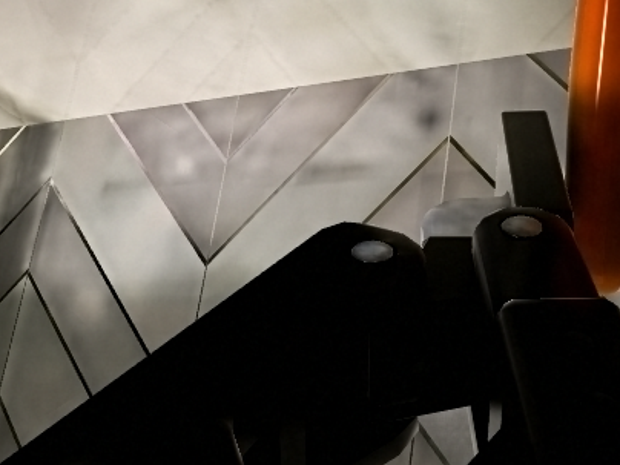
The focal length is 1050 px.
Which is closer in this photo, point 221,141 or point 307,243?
point 307,243

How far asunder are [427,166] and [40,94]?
282mm

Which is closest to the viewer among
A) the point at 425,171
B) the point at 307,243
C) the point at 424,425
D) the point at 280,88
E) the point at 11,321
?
the point at 307,243

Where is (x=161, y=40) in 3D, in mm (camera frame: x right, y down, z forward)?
(-82, -107, 593)

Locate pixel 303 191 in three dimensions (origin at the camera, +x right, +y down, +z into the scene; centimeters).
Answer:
(-0.4, -2.3, 59.3)

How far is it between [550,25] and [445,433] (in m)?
0.204

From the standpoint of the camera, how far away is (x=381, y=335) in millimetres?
119

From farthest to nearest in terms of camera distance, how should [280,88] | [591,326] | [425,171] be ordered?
[280,88], [425,171], [591,326]

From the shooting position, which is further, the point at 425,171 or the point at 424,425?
the point at 425,171

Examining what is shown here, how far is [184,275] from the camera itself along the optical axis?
2.040 feet

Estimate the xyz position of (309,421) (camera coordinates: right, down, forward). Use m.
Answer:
(0.000, 0.023, 0.128)

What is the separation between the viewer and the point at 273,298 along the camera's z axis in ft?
0.368

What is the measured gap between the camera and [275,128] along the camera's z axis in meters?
0.621

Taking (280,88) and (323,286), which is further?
(280,88)

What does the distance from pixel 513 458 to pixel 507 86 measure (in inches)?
18.27

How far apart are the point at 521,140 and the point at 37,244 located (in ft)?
1.937

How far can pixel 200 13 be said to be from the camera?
0.555 meters

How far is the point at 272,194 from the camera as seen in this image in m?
0.605

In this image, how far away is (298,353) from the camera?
106 mm

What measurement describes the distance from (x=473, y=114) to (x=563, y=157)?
0.060 meters

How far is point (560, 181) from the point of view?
140 mm

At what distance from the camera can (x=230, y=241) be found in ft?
2.003

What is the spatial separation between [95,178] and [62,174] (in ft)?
0.110
